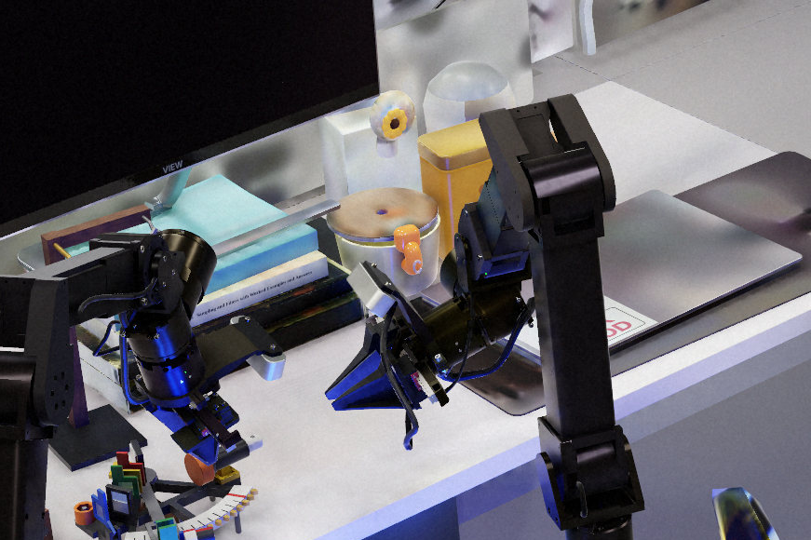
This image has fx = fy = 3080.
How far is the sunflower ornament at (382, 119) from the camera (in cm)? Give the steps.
True size ~ 4.7 cm
Edge pixels: (369, 113), (406, 132)
Size in the image = sqrt((406 - 369)**2 + (132 - 113)**2) = 42 px
Depth = focal length * true size / size in the image = 3080 * 4.7 / 42 = 344.7 cm
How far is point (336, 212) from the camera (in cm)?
333.9
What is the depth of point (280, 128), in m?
3.27
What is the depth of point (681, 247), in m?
3.33
